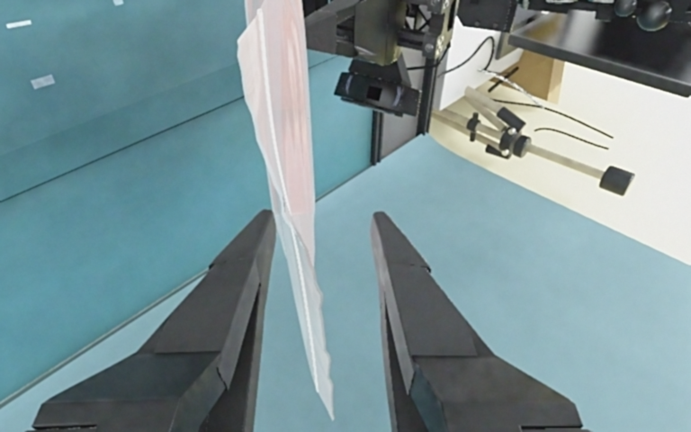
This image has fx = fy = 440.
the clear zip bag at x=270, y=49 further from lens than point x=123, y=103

No

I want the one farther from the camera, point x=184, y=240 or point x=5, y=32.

Point x=184, y=240

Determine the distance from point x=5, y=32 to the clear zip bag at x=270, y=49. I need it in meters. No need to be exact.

0.37 metres

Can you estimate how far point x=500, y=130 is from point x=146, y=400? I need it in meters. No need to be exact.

1.01 metres

